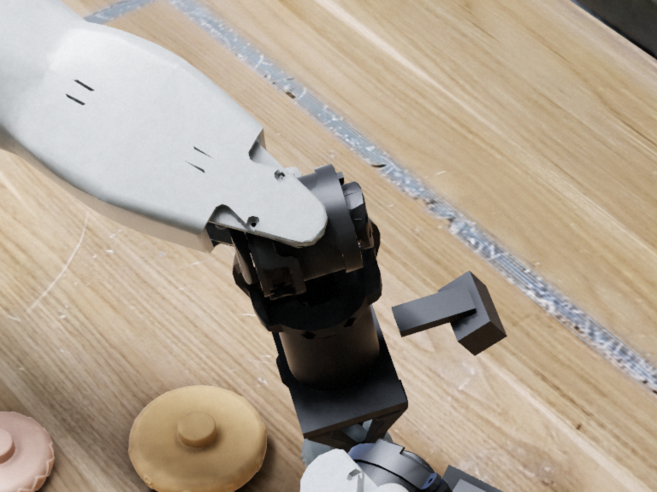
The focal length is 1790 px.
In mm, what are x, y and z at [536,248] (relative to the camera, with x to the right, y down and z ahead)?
(159, 2, 1362)

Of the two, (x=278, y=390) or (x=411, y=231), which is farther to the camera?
(x=411, y=231)

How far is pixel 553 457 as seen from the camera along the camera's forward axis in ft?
3.998

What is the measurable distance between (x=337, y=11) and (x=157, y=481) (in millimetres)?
542

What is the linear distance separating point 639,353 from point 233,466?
31.1 centimetres

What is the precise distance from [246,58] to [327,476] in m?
0.719

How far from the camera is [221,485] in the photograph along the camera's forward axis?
3.879 ft

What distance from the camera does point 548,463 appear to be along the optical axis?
121.5cm

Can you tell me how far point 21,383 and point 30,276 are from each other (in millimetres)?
105

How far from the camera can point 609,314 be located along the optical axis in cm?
131.3

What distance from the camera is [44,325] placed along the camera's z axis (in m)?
1.303

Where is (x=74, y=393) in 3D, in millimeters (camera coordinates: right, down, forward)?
(-178, 104, 1257)

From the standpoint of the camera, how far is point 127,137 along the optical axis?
96.4cm

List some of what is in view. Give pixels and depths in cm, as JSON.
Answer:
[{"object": "pink disc", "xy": [21, 454], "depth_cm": 119.6}, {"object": "orange disc", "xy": [189, 426], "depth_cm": 120.2}]

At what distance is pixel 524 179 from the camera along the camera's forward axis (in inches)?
55.74

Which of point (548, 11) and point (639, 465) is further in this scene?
point (548, 11)

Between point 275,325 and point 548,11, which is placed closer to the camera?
point 275,325

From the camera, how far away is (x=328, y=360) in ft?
3.454
